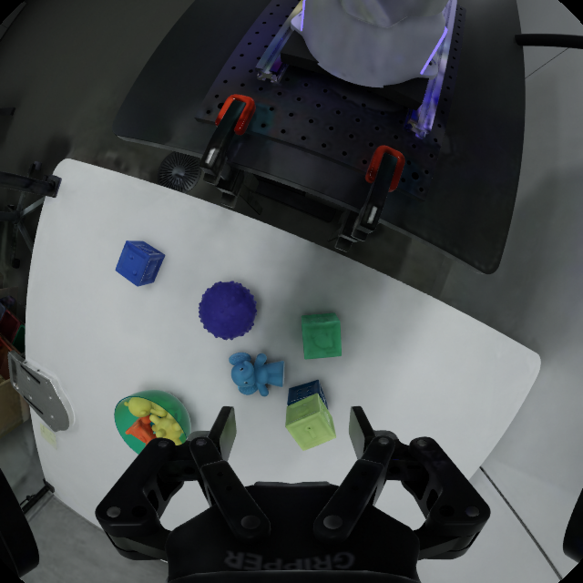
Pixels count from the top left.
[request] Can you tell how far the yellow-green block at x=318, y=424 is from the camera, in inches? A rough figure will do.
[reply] Its depth is about 13 inches.
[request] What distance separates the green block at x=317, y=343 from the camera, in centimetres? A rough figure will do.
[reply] 38 centimetres from the camera.
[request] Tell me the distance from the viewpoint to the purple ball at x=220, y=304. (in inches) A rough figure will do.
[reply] About 14 inches from the camera.
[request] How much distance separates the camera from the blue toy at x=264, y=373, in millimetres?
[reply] Depth: 415 millimetres.
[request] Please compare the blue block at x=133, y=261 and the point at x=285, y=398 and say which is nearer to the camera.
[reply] The nearer one is the blue block at x=133, y=261.
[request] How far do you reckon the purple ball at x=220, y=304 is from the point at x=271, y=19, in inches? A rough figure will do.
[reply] Best guess: 17 inches.
